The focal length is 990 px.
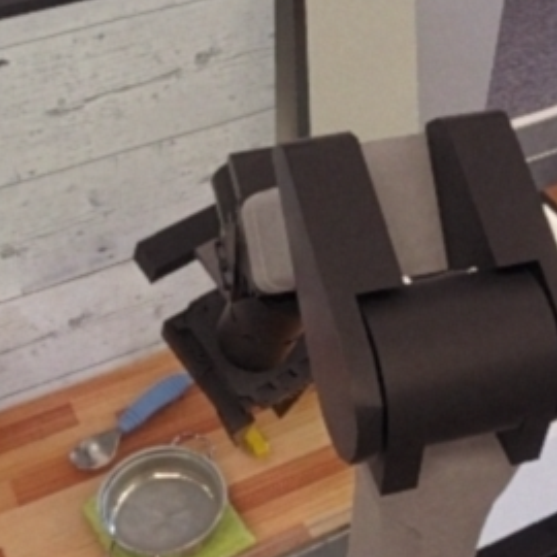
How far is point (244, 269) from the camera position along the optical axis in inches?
23.49

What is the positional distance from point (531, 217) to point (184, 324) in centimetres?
41.0

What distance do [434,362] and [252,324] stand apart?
342mm

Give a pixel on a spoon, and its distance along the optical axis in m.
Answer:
[141, 409], 0.845 m

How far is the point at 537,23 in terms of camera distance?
7.924ft

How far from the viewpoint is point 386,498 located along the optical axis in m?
0.379

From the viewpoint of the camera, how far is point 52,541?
76.8cm

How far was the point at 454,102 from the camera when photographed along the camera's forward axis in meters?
1.837

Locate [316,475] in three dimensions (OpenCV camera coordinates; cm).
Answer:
(3.2, 16.5, 81.2)

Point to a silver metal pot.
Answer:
(153, 518)

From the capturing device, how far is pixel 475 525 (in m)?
0.414

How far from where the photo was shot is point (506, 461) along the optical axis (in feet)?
1.247

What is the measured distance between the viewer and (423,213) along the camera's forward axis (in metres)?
0.404

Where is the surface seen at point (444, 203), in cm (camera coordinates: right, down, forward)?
(6.6, -2.9, 39.7)

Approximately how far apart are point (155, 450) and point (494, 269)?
47.3cm
